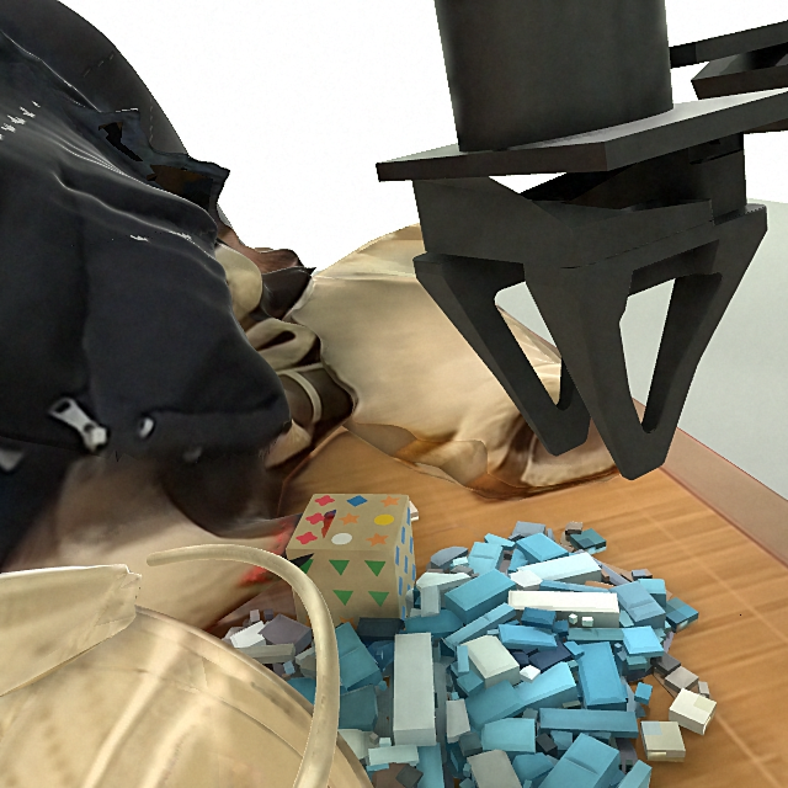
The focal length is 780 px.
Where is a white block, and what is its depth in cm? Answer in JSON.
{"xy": [695, 706], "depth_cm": 34.0}
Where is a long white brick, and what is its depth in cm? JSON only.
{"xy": [420, 686], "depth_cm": 34.5}
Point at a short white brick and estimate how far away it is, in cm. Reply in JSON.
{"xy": [488, 664], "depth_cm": 35.0}
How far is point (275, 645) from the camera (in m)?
0.39
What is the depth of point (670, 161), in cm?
20.0
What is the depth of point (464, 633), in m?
0.37
